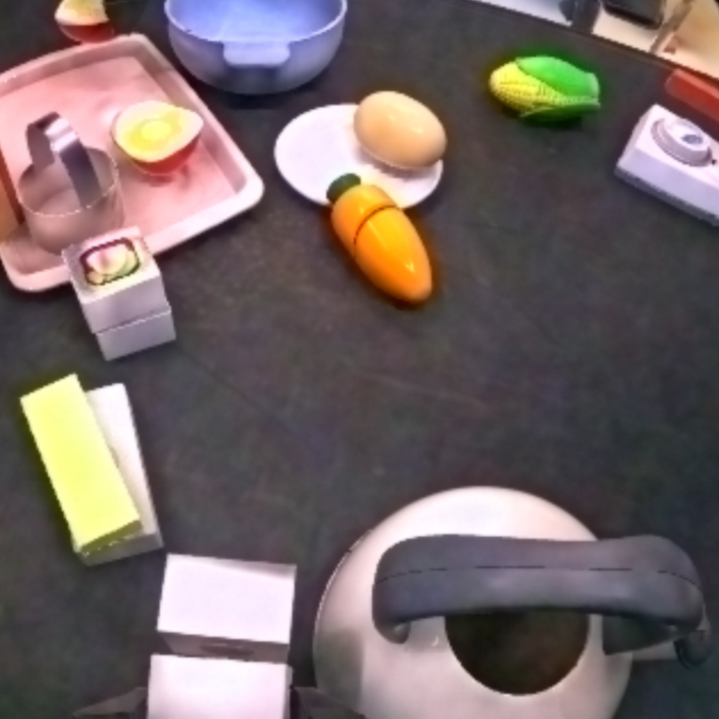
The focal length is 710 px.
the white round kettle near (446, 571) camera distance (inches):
7
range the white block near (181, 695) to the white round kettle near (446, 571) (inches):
3
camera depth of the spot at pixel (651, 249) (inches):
16
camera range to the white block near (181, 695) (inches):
7
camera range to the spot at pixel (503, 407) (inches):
13
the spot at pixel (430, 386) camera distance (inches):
13
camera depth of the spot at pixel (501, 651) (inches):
11
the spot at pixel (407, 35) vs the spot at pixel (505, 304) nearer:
spot at pixel (505, 304)
